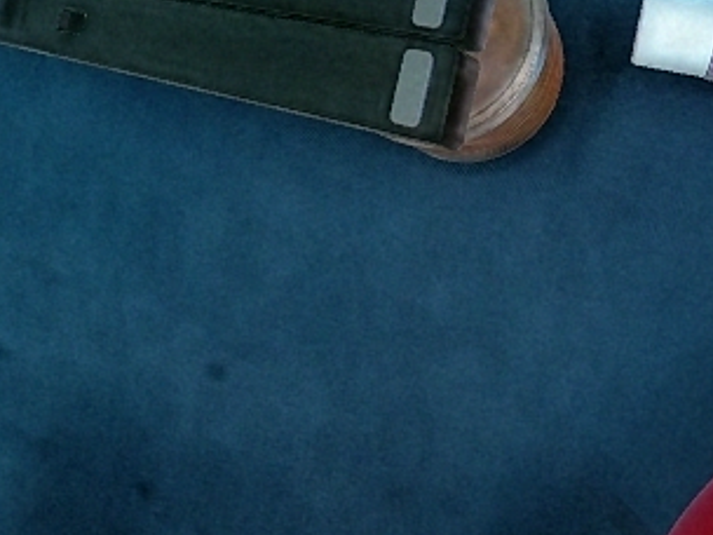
- the surface at column 449, row 522 distance from lens: 37 cm
- the surface at column 29, row 263 depth from viewpoint: 44 cm
- the surface at column 580, row 228 observed depth: 36 cm
